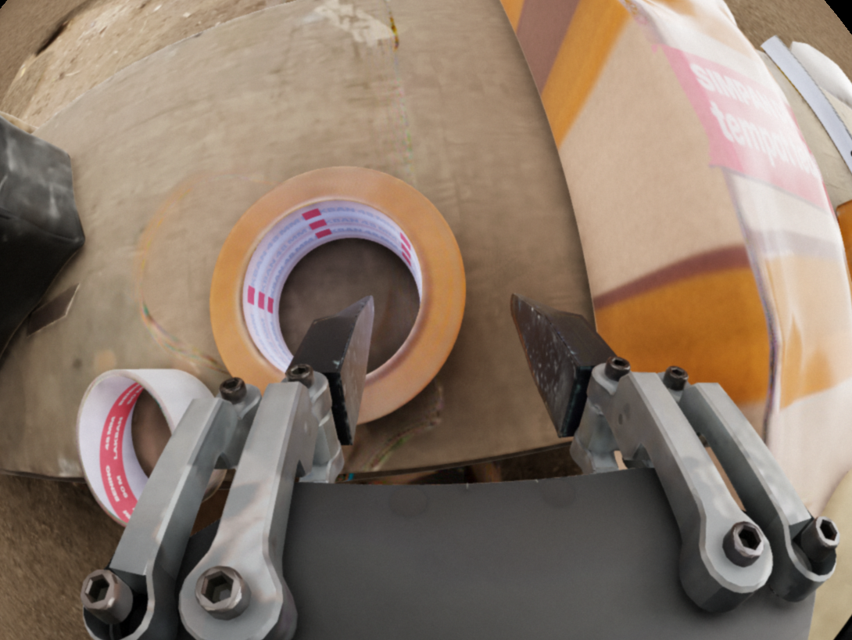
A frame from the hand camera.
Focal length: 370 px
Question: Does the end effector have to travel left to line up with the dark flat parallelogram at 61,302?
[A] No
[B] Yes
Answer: [B] Yes

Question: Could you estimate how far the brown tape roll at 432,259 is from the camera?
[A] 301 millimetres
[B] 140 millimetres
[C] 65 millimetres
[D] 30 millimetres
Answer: [B] 140 millimetres

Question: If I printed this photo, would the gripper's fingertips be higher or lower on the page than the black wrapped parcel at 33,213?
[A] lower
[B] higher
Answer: [A] lower

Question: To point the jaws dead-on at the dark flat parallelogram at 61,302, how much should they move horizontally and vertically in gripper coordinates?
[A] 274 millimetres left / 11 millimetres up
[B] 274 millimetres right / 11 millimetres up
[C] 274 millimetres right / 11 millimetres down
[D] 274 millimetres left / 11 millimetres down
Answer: [D] 274 millimetres left / 11 millimetres down

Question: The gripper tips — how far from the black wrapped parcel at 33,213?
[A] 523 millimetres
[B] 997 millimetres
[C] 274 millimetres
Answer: [C] 274 millimetres

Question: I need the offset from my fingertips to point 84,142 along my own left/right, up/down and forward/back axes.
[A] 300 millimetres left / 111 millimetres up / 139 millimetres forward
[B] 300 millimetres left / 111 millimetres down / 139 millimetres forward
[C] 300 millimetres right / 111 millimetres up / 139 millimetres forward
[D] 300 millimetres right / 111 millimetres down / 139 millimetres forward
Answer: [A] 300 millimetres left / 111 millimetres up / 139 millimetres forward

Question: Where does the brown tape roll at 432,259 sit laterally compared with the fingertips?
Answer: 3 millimetres left

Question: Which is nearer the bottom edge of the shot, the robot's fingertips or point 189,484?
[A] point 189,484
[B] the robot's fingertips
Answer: [A] point 189,484

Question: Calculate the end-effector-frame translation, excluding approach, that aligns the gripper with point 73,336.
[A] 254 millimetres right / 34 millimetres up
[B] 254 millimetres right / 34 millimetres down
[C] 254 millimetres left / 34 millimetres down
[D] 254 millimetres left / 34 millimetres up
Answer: [C] 254 millimetres left / 34 millimetres down

